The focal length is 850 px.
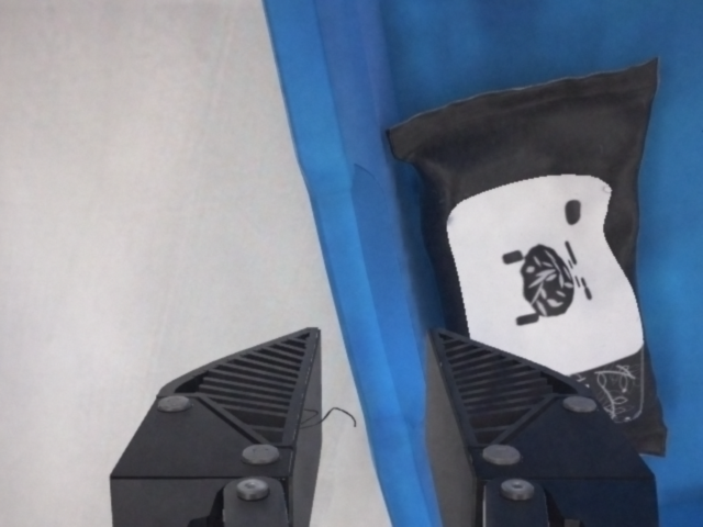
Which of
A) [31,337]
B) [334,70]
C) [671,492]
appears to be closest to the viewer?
[334,70]

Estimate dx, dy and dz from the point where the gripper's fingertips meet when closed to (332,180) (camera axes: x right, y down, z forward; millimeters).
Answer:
(-10, -47, 29)

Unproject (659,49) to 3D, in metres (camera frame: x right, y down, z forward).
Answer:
(0.097, -0.067, 0.267)

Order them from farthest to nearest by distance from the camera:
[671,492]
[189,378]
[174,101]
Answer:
[671,492] > [174,101] > [189,378]

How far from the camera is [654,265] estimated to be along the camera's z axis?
294 mm

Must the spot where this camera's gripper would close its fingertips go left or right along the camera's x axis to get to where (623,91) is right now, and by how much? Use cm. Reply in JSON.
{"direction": "right", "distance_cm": 7.6}

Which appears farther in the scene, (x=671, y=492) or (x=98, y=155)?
(x=671, y=492)

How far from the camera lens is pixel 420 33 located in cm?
26.5

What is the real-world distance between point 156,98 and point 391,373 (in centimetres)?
11.9

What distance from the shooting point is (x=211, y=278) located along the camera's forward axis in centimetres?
29.7

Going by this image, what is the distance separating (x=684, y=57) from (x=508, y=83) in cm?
5.6

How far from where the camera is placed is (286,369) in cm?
15.2

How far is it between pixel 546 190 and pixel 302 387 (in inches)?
5.43

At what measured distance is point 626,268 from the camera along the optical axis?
0.862 ft

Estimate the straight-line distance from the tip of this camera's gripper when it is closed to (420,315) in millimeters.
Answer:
89

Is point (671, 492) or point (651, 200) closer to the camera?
point (651, 200)

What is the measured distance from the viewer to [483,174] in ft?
0.806

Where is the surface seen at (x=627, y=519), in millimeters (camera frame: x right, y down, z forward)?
(33, 30, 100)

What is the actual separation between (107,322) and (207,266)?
0.140ft

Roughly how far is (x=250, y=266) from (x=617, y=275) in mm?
122

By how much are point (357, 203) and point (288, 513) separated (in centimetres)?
11.5

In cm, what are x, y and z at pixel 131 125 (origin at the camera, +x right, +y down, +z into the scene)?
(-7.2, -4.5, 27.7)

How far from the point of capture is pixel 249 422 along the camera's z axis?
13.3 cm

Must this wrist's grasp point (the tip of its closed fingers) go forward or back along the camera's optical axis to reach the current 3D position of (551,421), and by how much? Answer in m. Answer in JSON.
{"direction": "back", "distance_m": 0.052}

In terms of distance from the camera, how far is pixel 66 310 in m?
0.300

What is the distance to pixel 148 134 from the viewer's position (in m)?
0.278

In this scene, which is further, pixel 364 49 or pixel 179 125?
pixel 179 125
